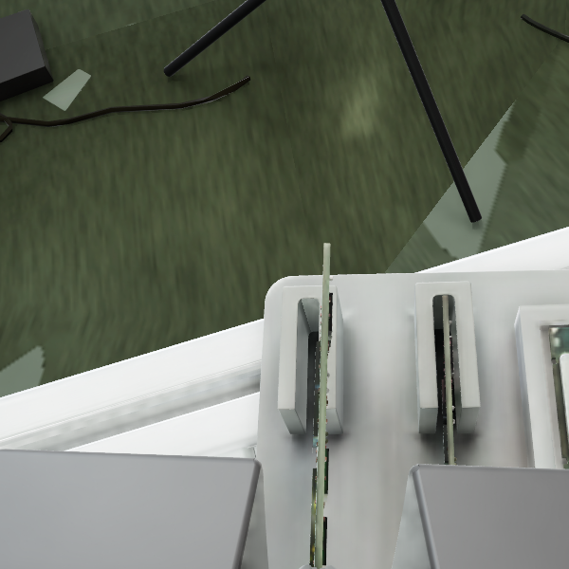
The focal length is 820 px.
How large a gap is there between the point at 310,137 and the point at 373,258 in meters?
0.240

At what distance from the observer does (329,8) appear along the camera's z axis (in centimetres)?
141.2

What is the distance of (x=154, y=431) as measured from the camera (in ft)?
0.801

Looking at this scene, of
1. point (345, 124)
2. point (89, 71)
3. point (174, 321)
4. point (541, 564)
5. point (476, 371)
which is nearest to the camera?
point (541, 564)

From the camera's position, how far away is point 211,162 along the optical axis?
4.277 ft

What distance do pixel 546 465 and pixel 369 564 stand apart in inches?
2.06

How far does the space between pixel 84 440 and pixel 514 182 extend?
3.458 ft

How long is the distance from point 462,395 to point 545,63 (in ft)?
3.995

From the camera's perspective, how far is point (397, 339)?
23.9cm

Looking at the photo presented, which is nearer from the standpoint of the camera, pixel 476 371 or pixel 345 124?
pixel 476 371

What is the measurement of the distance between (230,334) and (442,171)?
1033mm

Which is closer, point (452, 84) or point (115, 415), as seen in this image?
point (115, 415)

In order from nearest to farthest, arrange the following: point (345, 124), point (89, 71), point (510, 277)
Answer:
point (510, 277) < point (345, 124) < point (89, 71)

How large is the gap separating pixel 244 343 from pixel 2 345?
1.043m

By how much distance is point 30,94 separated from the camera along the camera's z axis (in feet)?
4.658

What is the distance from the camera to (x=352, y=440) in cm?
22.8

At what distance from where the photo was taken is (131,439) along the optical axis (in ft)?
0.801

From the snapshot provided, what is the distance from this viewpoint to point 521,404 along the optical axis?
225 millimetres

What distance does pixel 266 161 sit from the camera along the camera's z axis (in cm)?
129.0

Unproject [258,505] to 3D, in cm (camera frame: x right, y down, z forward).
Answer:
(-0.2, 1.4, 5.0)

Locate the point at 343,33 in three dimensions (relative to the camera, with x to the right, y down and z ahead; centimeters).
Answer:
(10.1, -42.7, 138.2)

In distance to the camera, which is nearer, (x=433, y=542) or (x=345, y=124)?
(x=433, y=542)

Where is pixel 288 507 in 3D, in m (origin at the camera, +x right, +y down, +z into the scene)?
(0.001, 0.061, 0.223)
